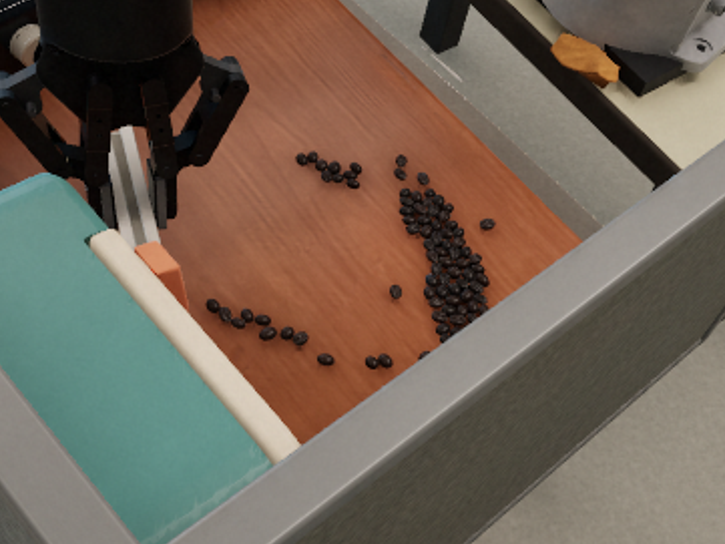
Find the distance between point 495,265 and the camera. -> 767 mm
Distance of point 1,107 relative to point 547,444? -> 341 mm
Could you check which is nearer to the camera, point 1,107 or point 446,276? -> point 1,107
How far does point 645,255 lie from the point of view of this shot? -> 474 mm
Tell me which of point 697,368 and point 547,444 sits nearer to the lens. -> point 547,444
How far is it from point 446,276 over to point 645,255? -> 283 mm
